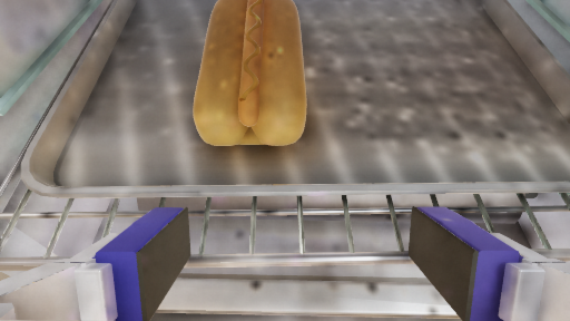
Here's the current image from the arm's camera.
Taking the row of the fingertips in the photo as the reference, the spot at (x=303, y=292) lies below it.
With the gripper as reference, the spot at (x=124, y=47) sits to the left.
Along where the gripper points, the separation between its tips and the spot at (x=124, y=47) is 8.3 centimeters.
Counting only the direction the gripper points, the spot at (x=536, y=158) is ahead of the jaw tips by 3.1 centimeters.
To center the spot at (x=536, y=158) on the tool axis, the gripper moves 11.0 centimeters to the right and 2.1 centimeters up.
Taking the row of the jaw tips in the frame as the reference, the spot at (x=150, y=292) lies below it.
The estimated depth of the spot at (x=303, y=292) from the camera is 16.4 centimeters.
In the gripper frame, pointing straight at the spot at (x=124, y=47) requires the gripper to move up.
